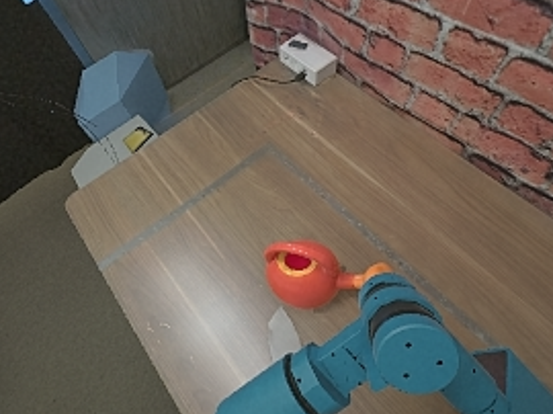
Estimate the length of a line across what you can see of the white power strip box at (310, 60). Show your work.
Actual size ≈ 14.5 cm
Endpoints: (286, 43), (331, 75)
Size in the image = √((331 − 286)² + (75 − 43)²) = 55 px
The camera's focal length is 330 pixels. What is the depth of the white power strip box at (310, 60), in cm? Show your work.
Depth = focal length × actual size / size in the image = 330 × 14.5 / 55 = 87.0 cm
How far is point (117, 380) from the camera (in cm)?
141.5
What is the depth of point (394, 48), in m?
0.644
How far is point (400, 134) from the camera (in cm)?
73.1
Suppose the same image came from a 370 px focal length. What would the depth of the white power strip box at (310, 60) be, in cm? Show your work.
Depth = focal length × actual size / size in the image = 370 × 14.5 / 55 = 97.5 cm
